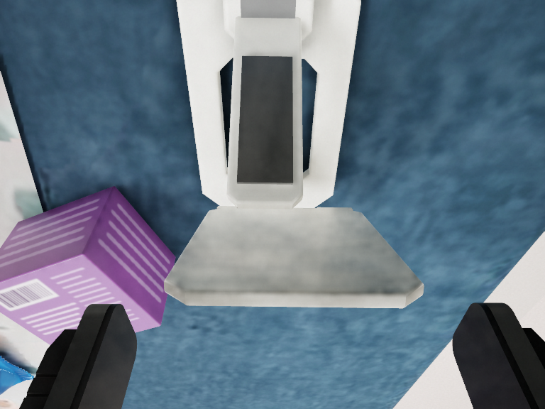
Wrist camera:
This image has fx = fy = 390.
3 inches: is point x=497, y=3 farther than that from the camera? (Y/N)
Y
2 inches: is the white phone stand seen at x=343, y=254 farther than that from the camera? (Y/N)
Y
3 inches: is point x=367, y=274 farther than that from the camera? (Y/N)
Y
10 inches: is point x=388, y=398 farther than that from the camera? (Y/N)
Y
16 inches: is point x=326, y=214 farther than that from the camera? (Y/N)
N
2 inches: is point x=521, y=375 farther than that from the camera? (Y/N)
Y
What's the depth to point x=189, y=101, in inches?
I'd say 6.8 inches.
